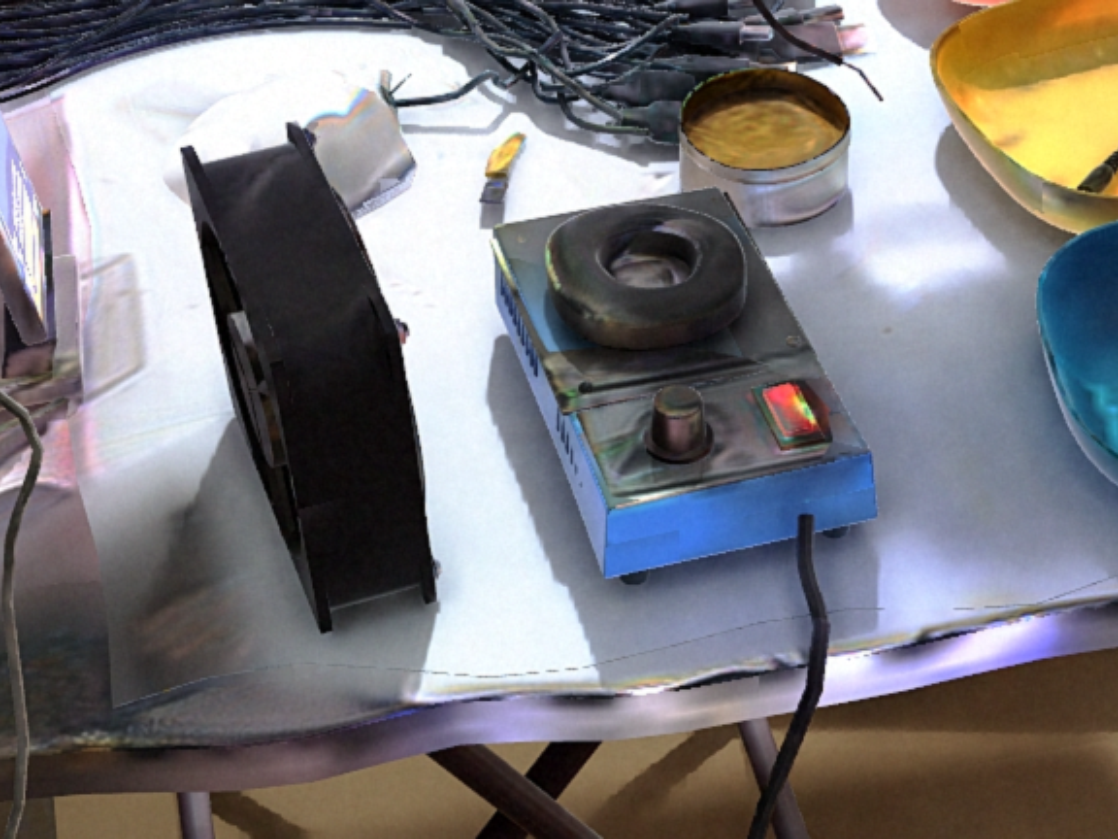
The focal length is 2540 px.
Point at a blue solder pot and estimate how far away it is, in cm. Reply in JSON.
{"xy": [680, 366], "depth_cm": 85.1}
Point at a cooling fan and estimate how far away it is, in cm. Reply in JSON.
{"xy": [334, 395], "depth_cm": 75.9}
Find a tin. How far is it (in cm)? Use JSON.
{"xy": [746, 146], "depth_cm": 99.1}
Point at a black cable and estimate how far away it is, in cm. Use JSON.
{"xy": [808, 536], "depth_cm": 81.3}
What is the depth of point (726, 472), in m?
0.81
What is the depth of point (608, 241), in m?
0.88
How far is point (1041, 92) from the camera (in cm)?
102.9
